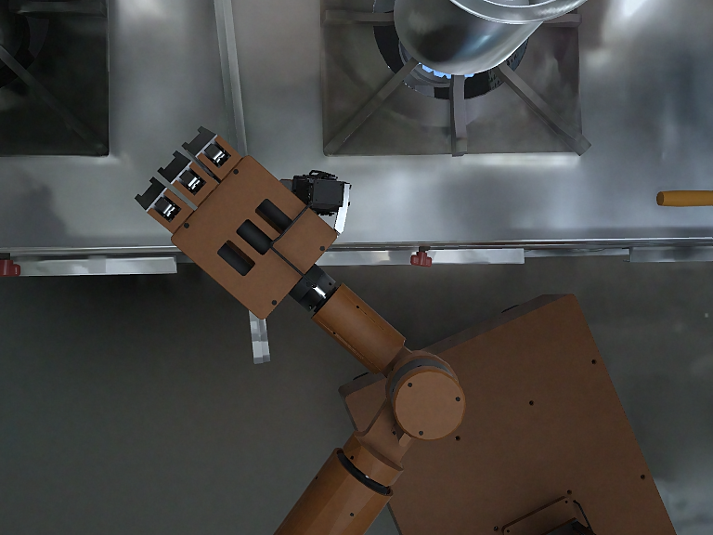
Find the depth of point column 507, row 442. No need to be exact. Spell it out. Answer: one hundred fifty-one centimetres
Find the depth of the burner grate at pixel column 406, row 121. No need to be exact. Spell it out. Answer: ninety-one centimetres
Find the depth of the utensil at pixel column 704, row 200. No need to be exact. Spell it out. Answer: ninety-four centimetres
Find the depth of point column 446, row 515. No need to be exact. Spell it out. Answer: one hundred forty-eight centimetres
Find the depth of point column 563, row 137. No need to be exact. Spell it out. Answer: ninety-three centimetres
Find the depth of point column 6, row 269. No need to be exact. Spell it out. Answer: ninety-nine centimetres
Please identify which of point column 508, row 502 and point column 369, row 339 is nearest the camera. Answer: point column 369, row 339
